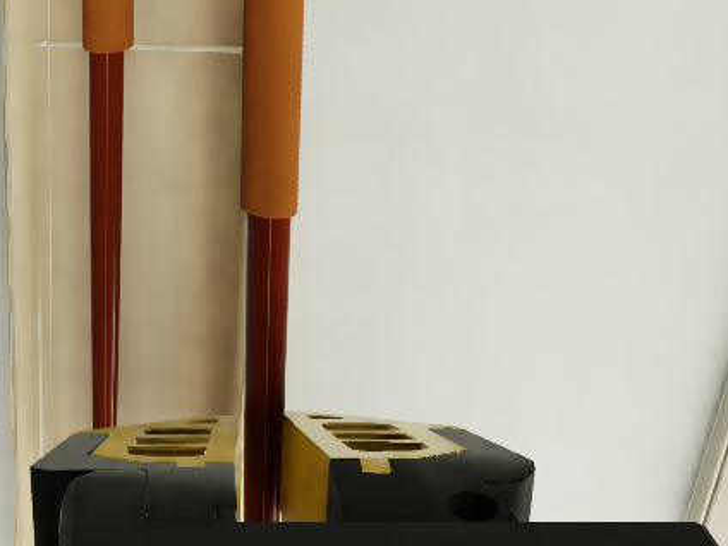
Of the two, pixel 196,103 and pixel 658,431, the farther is pixel 658,431.
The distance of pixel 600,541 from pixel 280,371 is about 82 mm.
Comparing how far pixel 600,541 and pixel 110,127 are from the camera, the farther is pixel 110,127.
